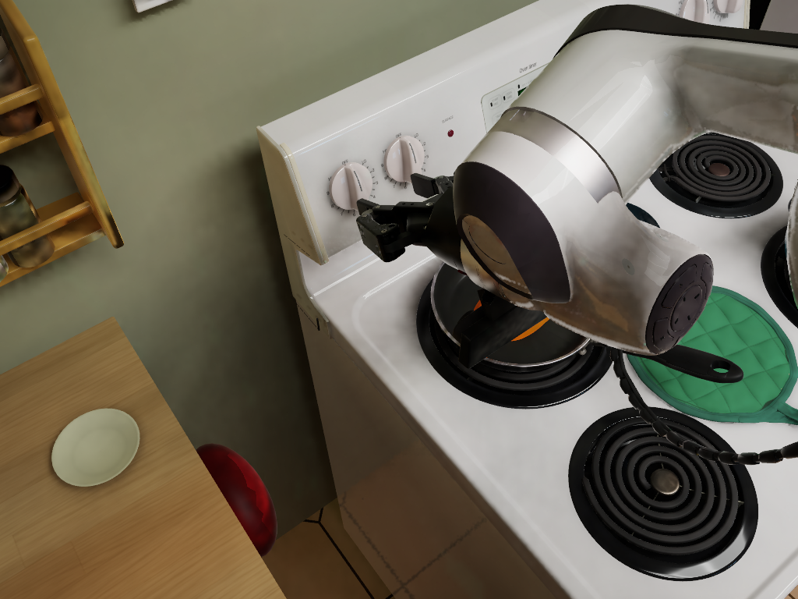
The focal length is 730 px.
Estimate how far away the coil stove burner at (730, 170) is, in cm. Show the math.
Actual span ≈ 13.7 cm
Endpoints: (671, 159), (769, 178)
Span in the image = √((769 − 671)² + (178 − 159)²) = 100 px
Distance from the camera = focal length × actual span / span in the image = 730 × 13.7 / 100 = 100.0 cm
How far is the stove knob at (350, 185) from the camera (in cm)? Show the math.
Actual span ≈ 5.2 cm
Endpoints: (343, 209), (358, 163)
Span in the image = √((358 − 343)² + (209 − 163)²) = 48 px
Distance from the camera = focal length × actual span / span in the image = 730 × 5.2 / 48 = 79.1 cm
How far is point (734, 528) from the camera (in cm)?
74.1
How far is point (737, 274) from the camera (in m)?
0.940
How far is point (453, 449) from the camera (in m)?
0.790
